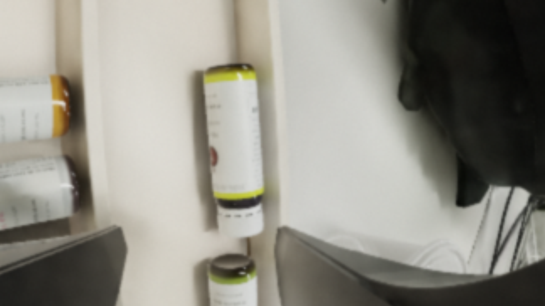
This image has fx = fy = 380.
How far away does the black backpack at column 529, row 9 sit from the point where this was shot in meters? A rough figure will do.
0.19 m.
would 0.1 m of forward travel leave the gripper short of pixel column 478, row 91
(yes/no)
Yes.
How far is pixel column 179, row 56 from the end of the gripper fingers in meters? A rough figure will do.
0.09 m.
